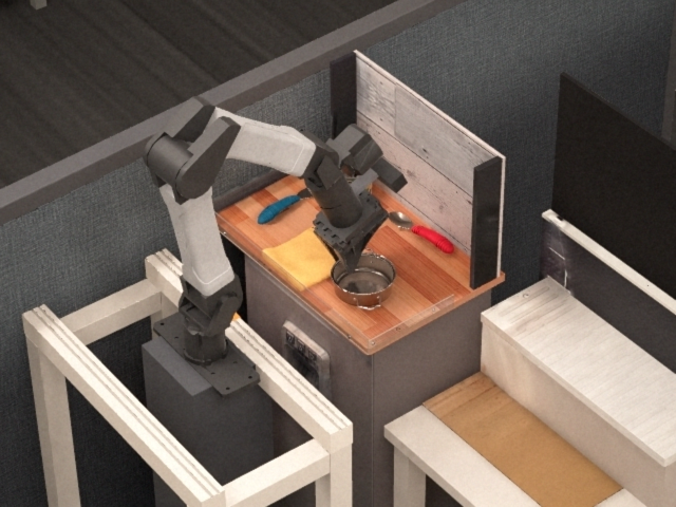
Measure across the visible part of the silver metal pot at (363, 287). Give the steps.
True span ~ 10.2 cm
Edge pixels: (335, 262), (389, 295)
Span in pixels = sqrt((389 - 335)**2 + (295 - 262)**2) = 63 px
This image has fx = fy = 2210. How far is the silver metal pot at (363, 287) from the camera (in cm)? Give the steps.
Depth = focal length * true span / span in pixels = 2210 * 10.2 / 63 = 357.8 cm
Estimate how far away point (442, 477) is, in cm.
340.1
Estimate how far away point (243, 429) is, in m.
3.391
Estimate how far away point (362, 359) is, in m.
3.409
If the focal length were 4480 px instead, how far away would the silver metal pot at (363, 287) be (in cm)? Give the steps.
Depth = focal length * true span / span in pixels = 4480 * 10.2 / 63 = 725.3 cm
